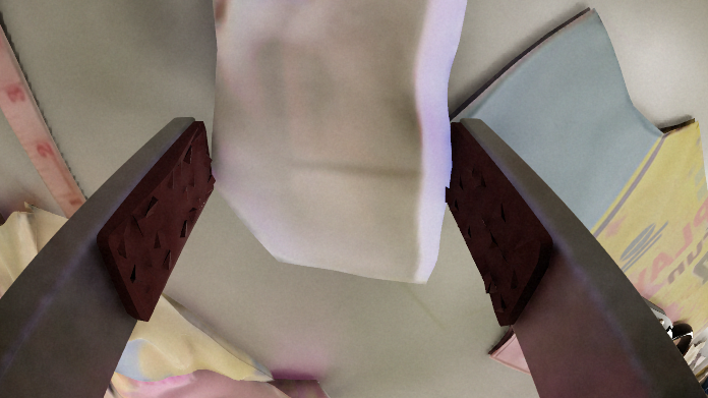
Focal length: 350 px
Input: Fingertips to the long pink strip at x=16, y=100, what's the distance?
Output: Approximately 123 mm
